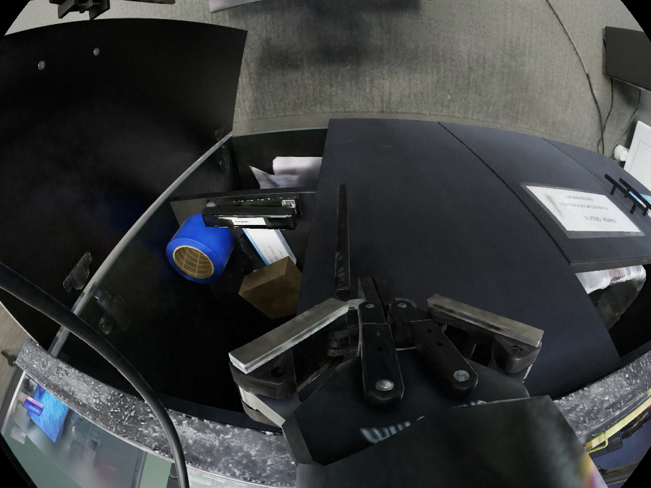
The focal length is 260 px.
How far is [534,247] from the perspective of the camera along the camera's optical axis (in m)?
0.243

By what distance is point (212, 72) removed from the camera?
1.470ft

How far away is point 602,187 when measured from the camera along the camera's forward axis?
367mm

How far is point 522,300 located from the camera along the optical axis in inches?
7.55

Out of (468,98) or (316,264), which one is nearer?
(316,264)

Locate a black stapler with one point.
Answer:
[259, 212]

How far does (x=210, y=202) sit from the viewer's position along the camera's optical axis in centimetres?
41.7

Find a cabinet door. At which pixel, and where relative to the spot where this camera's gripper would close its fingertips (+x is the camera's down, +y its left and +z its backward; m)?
[573, 208], offset (-0.089, -0.382, -0.130)

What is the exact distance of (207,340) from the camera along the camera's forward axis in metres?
0.558

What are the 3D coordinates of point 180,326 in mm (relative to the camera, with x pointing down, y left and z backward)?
(166, 290, -455)

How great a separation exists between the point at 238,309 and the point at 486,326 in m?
0.629

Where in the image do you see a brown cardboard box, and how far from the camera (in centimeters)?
[277, 286], 46.0 centimeters

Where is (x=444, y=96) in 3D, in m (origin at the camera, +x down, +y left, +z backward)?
(-0.470, -0.377, -0.690)

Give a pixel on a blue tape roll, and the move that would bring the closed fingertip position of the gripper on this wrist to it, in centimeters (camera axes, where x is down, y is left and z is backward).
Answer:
[186, 250], offset (-1.7, 29.9, -29.5)

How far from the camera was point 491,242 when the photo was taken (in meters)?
0.255

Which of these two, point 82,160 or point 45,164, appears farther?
point 82,160

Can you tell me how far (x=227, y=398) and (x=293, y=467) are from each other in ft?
2.142

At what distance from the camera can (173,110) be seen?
14.37 inches

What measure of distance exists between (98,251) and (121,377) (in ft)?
0.623

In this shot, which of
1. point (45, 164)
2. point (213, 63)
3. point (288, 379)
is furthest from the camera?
point (213, 63)

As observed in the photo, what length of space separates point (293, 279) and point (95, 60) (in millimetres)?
445
